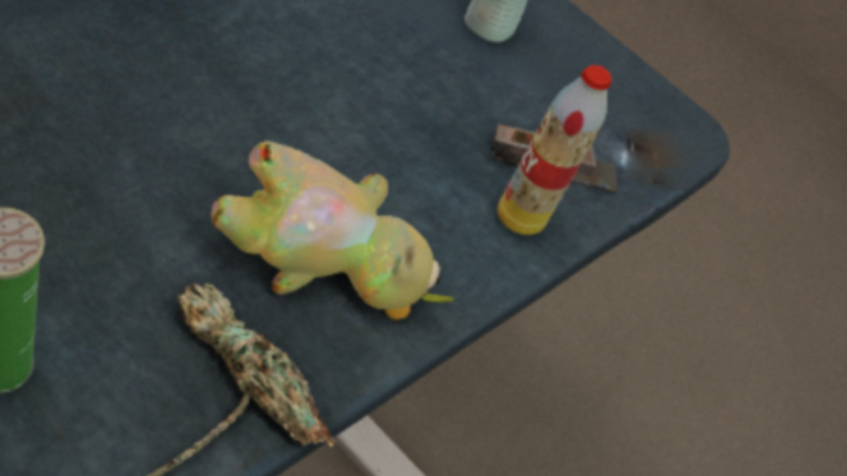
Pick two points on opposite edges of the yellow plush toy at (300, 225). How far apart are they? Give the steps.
Actual size: about 23.1 cm
Endpoints: (217, 200), (438, 267)
Apparent size = sqrt((438 - 217)^2 + (267 - 200)^2) = 231 px
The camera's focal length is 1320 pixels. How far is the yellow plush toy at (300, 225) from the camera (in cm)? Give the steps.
Distance from the camera = focal length * actual size / apparent size = 1320 * 23.1 / 231 = 132.0 cm
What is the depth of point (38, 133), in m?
1.416
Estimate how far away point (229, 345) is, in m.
1.257
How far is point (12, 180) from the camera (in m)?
1.371
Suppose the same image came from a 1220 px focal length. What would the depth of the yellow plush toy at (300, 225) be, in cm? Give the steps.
Distance from the camera = focal length * actual size / apparent size = 1220 * 23.1 / 231 = 122.0 cm
